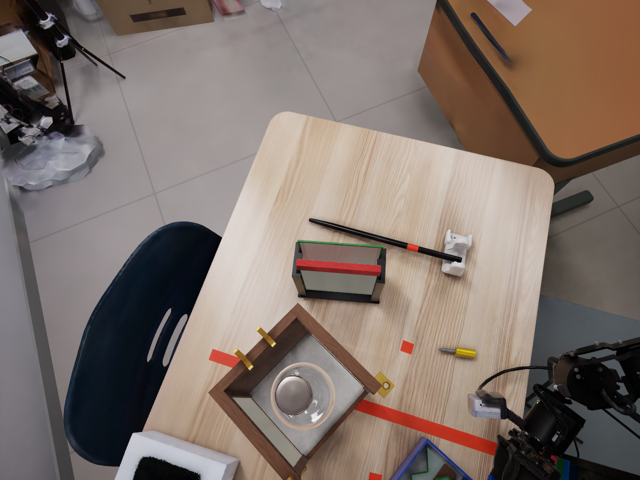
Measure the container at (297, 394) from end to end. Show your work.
Actual size: about 4.7 cm
Edges: (275, 395), (312, 395)
Apparent size = 312 - 275 = 37 px
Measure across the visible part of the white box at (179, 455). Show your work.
Actual size: about 15.6 cm
Edges: (123, 455), (227, 455)
Apparent size = 227 - 123 = 104 px
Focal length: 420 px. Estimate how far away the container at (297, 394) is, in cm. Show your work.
Depth = focal length * actual size / apparent size = 420 * 4.7 / 37 = 53.4 cm
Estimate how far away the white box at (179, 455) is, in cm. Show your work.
Depth = focal length * actual size / apparent size = 420 * 15.6 / 104 = 63.0 cm
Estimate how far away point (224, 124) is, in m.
1.80
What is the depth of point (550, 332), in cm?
122.1
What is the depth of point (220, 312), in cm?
78.4
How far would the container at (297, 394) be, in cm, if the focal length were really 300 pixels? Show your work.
Depth = focal length * actual size / apparent size = 300 * 4.7 / 37 = 38.1 cm
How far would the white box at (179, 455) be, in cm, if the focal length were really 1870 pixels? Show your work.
Depth = focal length * actual size / apparent size = 1870 * 15.6 / 104 = 280.5 cm
